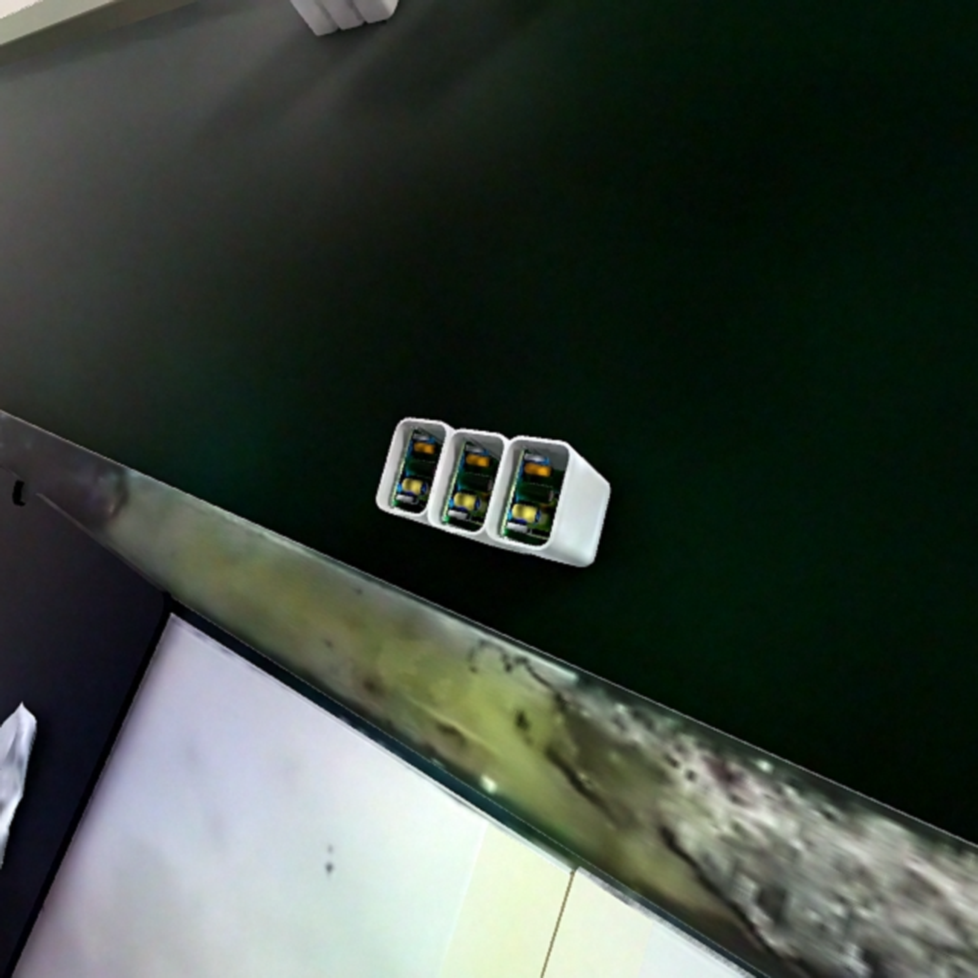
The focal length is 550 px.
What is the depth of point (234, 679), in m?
0.26
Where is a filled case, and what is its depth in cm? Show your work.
Pixel: (547, 506)
Opposite edges: (536, 556), (565, 442)
Size in the image = sqrt((565 - 536)^2 + (556 - 442)^2) = 118 px
Real size: about 3.8 cm
Depth = focal length * real size / size in the image = 550 * 3.8 / 118 = 17.7 cm
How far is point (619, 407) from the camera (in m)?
0.23
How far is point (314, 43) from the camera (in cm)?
39.4
